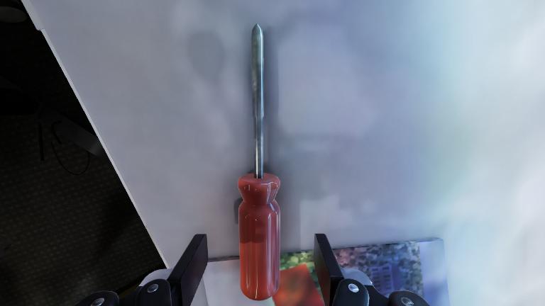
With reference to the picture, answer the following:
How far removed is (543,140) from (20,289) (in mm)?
1683

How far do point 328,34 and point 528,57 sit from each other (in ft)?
0.61

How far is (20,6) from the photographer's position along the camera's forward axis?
67.2 cm

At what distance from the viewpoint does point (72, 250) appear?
2.915ft

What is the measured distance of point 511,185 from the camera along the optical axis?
199 millimetres

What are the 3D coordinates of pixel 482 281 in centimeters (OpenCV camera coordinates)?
(23.6, 14.5, 22.0)

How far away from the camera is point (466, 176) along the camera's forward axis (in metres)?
0.19

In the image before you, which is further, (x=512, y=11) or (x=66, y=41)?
(x=512, y=11)

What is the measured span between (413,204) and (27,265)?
57.78 inches

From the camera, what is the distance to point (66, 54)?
11.6 centimetres

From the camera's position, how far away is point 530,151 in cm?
19.4

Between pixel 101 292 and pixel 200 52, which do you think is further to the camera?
pixel 200 52

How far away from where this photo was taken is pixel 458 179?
0.18m

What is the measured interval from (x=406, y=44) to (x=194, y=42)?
0.16 metres

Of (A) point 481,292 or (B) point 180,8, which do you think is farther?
(A) point 481,292

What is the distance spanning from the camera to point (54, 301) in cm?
92.1

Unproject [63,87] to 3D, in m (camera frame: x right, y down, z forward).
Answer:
(-0.814, -0.256, 0.764)
